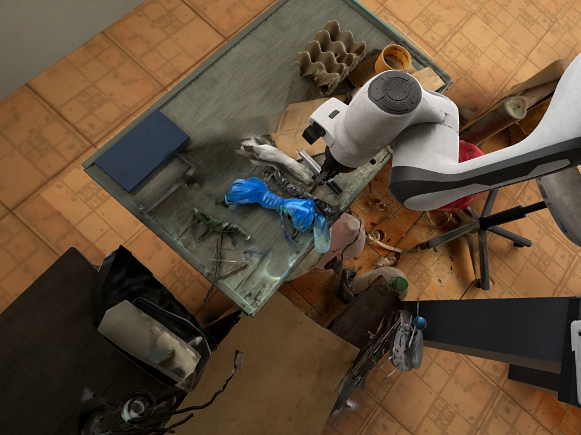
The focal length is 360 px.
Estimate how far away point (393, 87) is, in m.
0.484
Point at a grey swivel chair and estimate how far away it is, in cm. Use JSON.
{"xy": [561, 200], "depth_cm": 102.0}
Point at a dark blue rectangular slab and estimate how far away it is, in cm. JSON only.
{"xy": [147, 138], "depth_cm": 77.9}
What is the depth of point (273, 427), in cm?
95.2
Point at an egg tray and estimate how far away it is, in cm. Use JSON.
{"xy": [332, 52], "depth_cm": 88.2}
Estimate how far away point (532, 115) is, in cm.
172.5
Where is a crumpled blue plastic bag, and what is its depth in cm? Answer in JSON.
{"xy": [293, 207], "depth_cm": 76.6}
